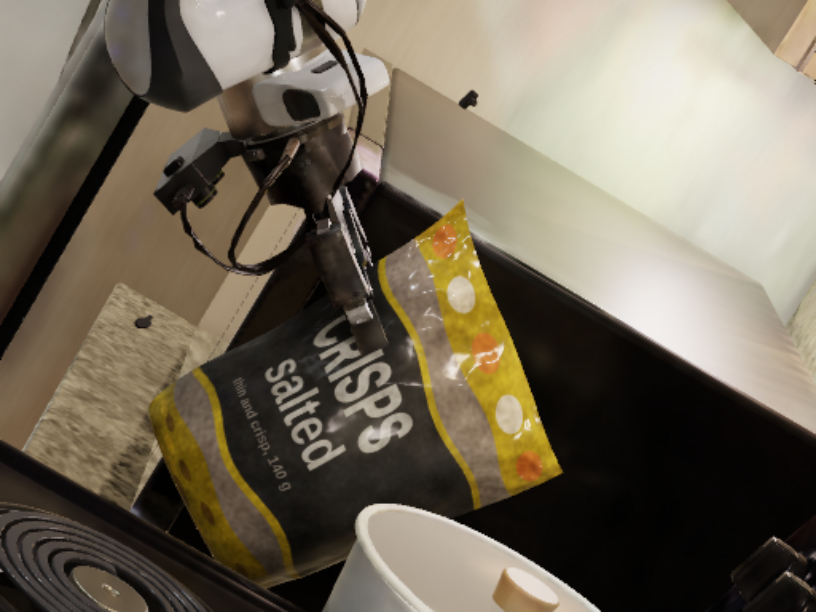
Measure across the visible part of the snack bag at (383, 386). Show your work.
True size ≈ 26.9 cm
Opposite edges: (169, 470), (511, 337)
Size in the image = √((511 - 169)² + (470 - 337)²) = 367 px
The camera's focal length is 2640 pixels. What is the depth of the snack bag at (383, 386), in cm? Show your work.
Distance = focal length · true size / size in the image = 2640 · 26.9 / 367 = 193.5 cm
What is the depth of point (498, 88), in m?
2.658
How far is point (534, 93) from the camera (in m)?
2.658
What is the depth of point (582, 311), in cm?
202.2
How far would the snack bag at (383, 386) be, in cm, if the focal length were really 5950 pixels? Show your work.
Distance = focal length · true size / size in the image = 5950 · 26.9 / 367 = 436.1 cm
